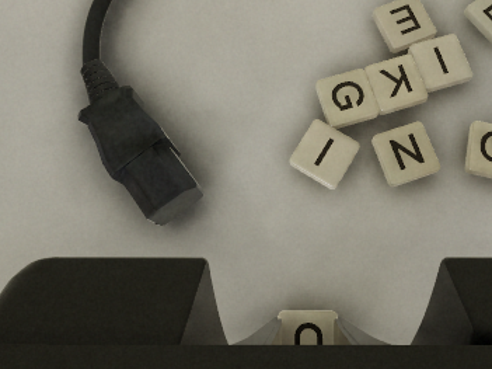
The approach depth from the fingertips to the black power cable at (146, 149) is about 2.7 centimetres.
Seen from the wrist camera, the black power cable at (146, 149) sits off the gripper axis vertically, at 4.9 centimetres up.
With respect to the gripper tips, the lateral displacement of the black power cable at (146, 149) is 5.0 centimetres to the left.
